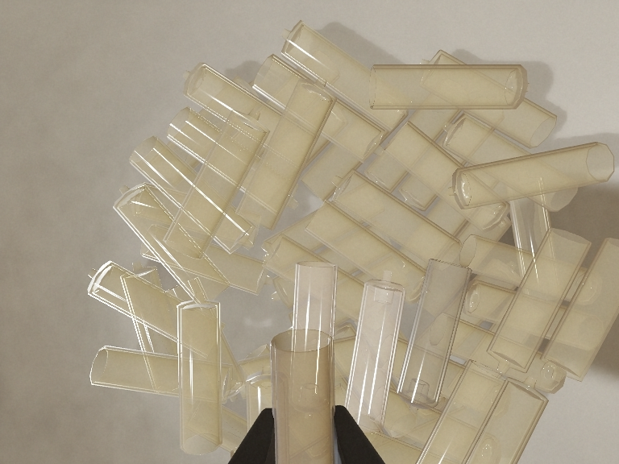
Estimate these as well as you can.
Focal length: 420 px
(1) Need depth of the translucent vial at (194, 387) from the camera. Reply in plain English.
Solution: The camera is 13.8 cm from the translucent vial at (194, 387).
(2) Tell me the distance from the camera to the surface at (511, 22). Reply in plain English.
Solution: Its depth is about 15.6 cm.
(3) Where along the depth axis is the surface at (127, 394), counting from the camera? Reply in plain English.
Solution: 17.1 cm.
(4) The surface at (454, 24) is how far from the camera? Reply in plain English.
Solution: Its depth is about 16.1 cm.
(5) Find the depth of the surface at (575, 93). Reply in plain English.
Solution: It's 16.0 cm away.
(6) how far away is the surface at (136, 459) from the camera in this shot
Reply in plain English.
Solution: It's roughly 16.5 cm from the lens.
